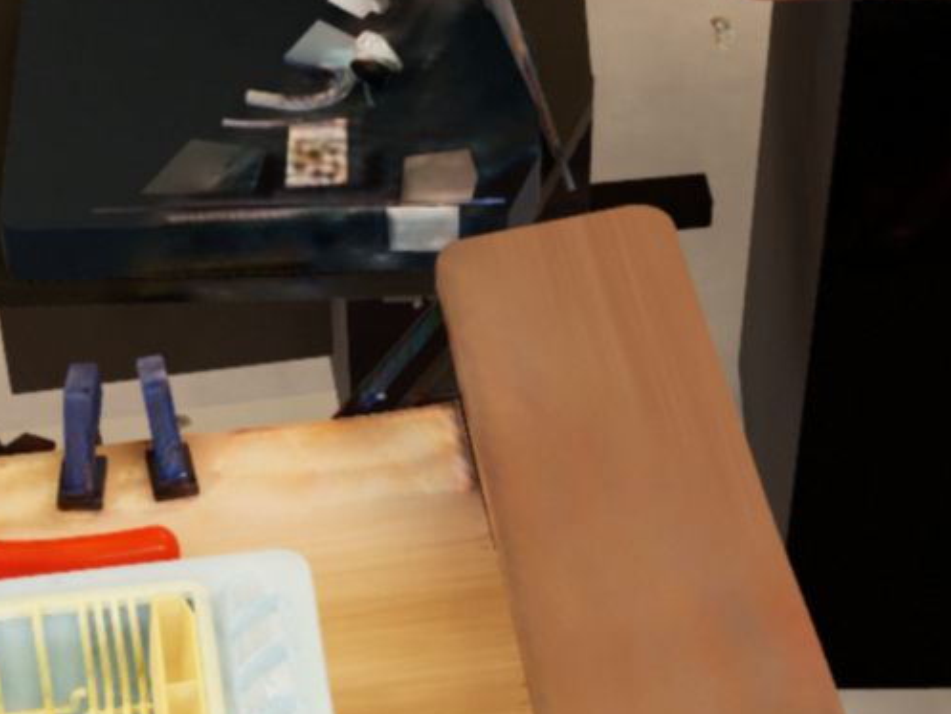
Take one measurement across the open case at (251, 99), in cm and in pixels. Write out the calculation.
Physical size ~ 33.4 cm
Edge pixels: (6, 157), (527, 34)
Size in pixels = sqrt((527 - 6)**2 + (157 - 34)**2) = 535 px
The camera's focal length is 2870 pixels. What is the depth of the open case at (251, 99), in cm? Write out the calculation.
Distance = focal length * physical size / size in pixels = 2870 * 33.4 / 535 = 179.2 cm
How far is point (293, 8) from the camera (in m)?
1.88
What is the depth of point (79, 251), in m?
1.76
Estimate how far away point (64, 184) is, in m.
1.78
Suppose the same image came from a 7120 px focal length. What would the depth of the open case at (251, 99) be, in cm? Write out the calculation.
Distance = focal length * physical size / size in pixels = 7120 * 33.4 / 535 = 444.5 cm
